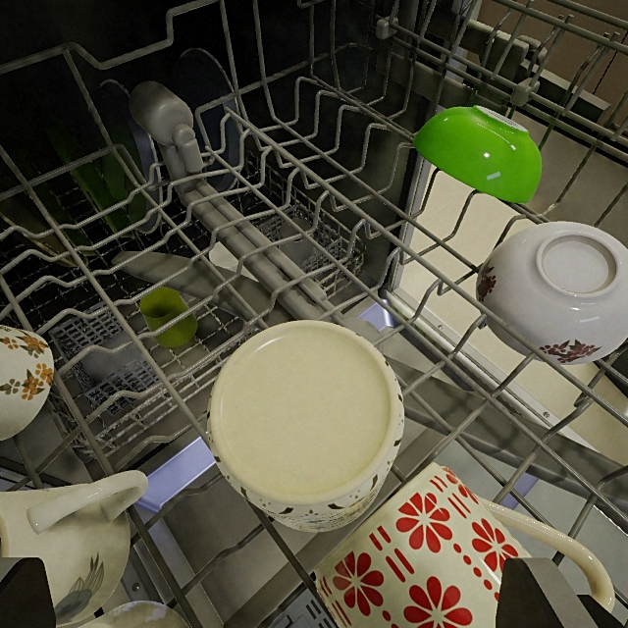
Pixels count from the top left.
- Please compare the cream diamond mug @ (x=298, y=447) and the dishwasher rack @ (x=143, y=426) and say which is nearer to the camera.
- the cream diamond mug
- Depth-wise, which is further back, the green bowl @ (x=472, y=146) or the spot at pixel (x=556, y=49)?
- the spot at pixel (x=556, y=49)
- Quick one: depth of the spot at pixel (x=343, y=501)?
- about 14.4 centimeters
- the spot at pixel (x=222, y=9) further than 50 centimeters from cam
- no
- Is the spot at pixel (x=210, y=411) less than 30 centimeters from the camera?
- yes
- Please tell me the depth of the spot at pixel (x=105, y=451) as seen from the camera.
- about 58.7 centimeters
